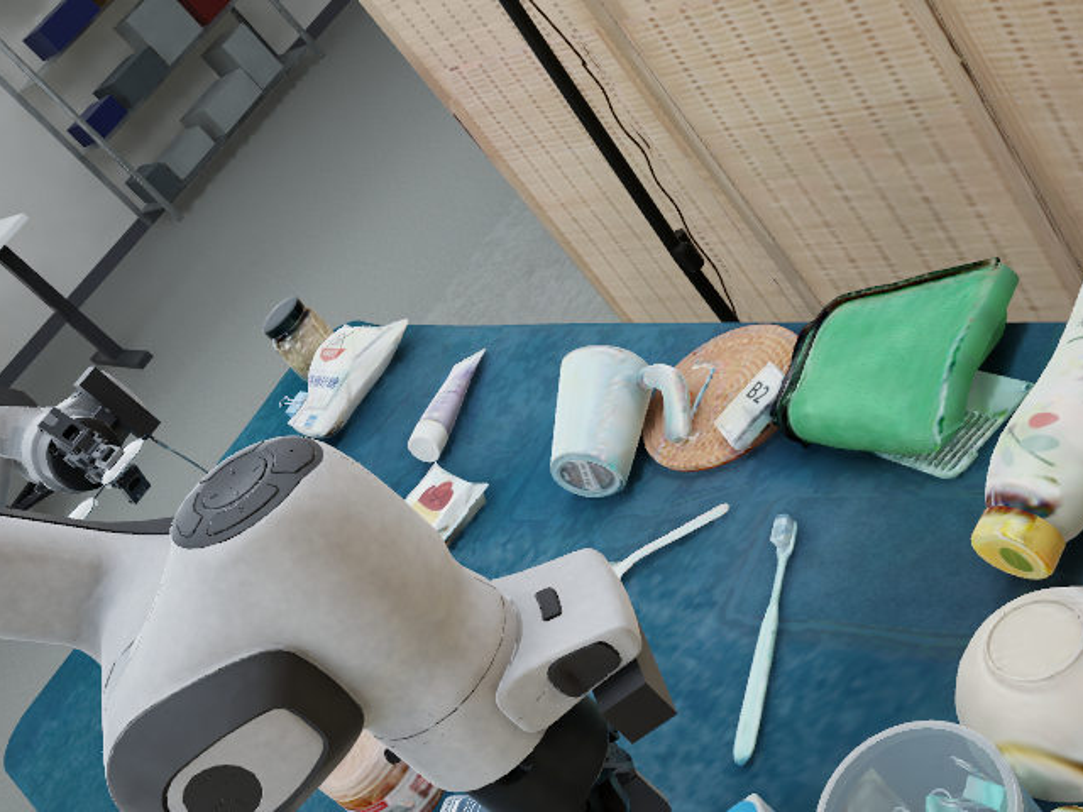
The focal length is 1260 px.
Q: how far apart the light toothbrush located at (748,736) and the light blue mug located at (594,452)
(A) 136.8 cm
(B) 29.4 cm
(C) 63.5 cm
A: (B) 29.4 cm
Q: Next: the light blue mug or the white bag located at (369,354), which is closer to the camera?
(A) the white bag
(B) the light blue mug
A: (B) the light blue mug
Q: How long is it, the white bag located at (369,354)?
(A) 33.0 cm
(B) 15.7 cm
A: (B) 15.7 cm
